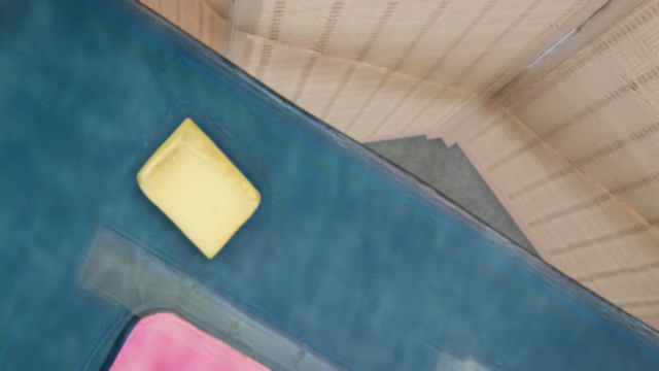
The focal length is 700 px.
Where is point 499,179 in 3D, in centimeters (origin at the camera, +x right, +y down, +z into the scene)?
(35.0, -1.2, 143.0)

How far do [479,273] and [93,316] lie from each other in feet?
1.232

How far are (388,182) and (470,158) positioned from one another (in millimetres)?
806

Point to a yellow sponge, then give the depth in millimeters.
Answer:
(184, 172), 642 millimeters

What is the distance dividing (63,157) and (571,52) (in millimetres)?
737

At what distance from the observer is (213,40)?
0.891m

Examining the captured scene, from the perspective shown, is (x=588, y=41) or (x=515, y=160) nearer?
(x=588, y=41)

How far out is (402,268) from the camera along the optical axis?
693 millimetres

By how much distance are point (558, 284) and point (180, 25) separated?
64.5 centimetres

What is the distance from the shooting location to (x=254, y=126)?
69.8 cm

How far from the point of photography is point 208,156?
650 mm

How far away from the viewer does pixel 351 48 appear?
920 millimetres

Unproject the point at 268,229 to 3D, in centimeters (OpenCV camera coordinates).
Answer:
(-6.0, 4.3, 67.8)

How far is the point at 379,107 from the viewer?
121.9 cm

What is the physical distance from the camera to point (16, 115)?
2.164ft

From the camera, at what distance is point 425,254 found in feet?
2.298

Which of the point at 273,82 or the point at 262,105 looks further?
the point at 273,82

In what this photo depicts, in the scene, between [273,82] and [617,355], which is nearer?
[617,355]
